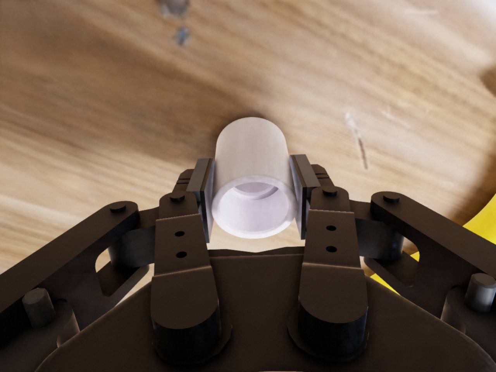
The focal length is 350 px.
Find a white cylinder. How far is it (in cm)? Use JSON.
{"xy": [268, 208], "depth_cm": 15.4}
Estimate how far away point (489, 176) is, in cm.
19.5
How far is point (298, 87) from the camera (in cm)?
16.0
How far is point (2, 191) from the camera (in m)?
0.194
